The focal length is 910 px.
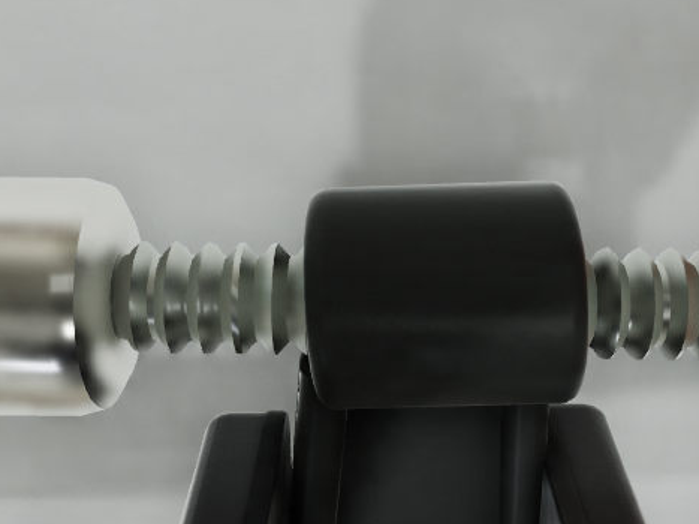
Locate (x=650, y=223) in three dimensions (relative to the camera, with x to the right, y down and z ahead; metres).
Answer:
(0.038, -0.005, 0.114)

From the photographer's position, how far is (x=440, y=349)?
6.5 cm

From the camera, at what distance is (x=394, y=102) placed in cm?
11.0

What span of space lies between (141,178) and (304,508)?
0.053 meters

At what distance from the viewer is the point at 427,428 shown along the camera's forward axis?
2.97 inches

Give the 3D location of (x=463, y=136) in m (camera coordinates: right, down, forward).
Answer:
(0.014, -0.015, 0.111)

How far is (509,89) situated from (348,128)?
2.0cm

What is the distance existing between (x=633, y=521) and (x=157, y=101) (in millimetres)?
73

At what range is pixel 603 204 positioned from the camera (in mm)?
114

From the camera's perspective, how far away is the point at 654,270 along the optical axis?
6.8cm

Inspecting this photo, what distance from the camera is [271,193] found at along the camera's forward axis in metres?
0.114

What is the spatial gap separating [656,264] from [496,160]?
44mm

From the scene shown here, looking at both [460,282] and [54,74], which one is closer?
[460,282]

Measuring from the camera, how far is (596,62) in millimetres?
107

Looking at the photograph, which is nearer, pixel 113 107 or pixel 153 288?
pixel 153 288

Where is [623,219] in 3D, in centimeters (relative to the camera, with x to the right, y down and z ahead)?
(3.5, -0.5, 11.4)

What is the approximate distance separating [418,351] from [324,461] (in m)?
0.015

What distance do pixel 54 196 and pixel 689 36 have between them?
2.97 inches

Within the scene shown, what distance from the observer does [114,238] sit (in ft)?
0.231

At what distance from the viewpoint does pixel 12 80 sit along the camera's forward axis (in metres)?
0.110

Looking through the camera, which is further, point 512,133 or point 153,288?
point 512,133
